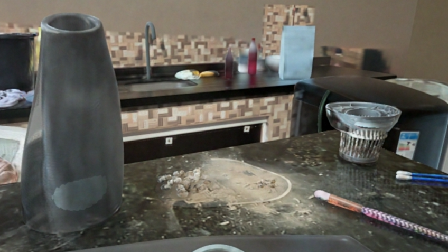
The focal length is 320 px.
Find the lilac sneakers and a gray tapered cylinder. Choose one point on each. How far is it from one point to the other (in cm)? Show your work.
Lilac sneakers: at (15, 99), depth ≈ 118.6 cm
Gray tapered cylinder: at (68, 152), depth ≈ 26.2 cm
Difference across the image ≈ 58.9 cm
Depth difference = 118.6 - 26.2 = 92.4 cm
Straight-line distance = √(difference across the image² + depth difference²) = √(58.9² + 92.4²) = 109.6 cm
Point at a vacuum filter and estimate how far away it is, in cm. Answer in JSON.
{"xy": [366, 128], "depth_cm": 39.2}
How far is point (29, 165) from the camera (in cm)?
26.6
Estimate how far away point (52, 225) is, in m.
0.28
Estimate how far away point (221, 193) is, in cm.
33.9
